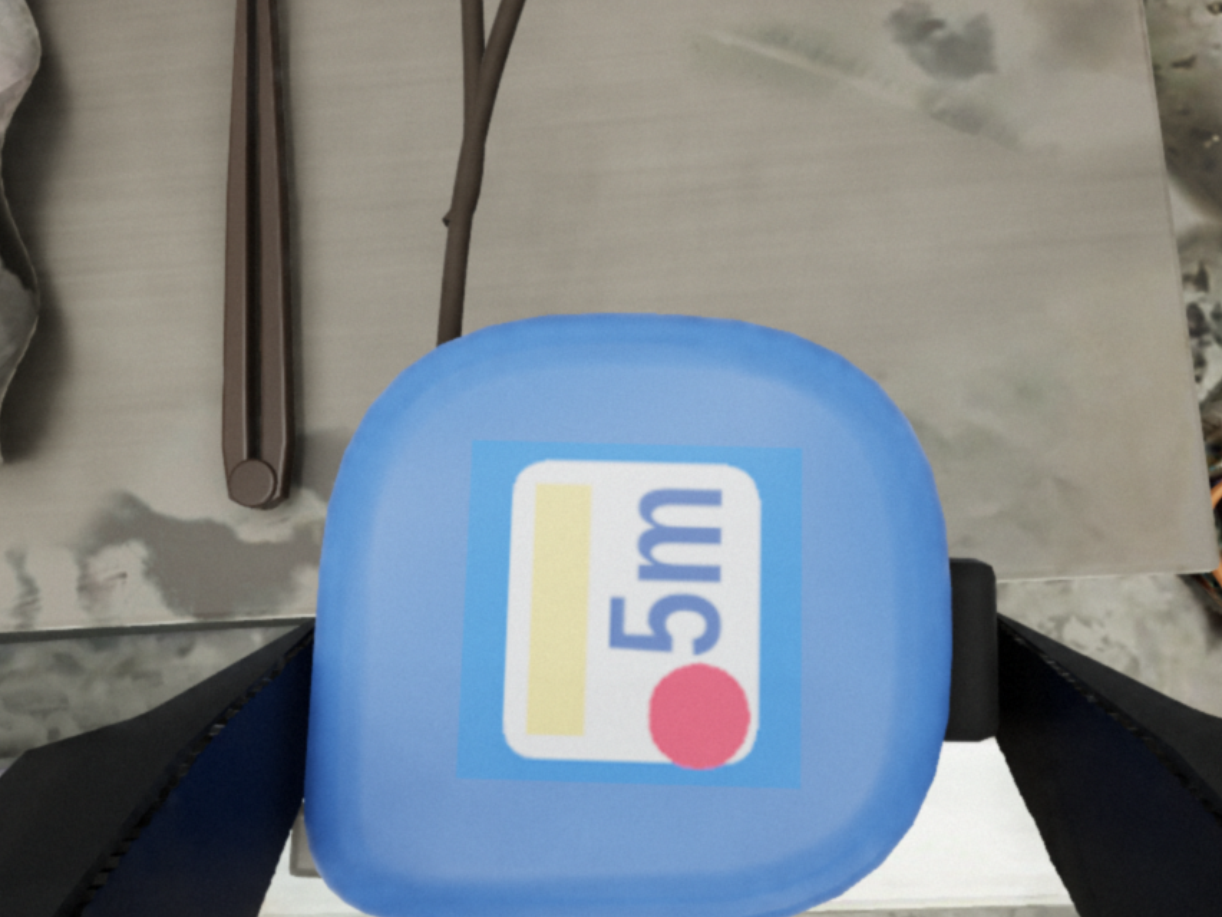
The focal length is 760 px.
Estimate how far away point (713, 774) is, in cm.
6.6
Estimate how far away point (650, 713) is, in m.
0.066
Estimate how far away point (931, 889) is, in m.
0.311
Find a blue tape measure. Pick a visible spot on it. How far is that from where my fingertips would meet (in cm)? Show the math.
Where the fingertips would meet: pixel (656, 604), depth ≈ 8.9 cm
Blue tape measure: pixel (554, 617), depth ≈ 6.7 cm
Ahead = object depth - fingertip depth = 6.7 - 8.9 = -2.2 cm
Right of the fingertips ≈ -1.0 cm
Down from the fingertips ≈ -0.1 cm
Total distance = √(ahead² + right² + down²) = √((-2.2)² + (-1.0)² + (-0.1)²) = 2.4 cm
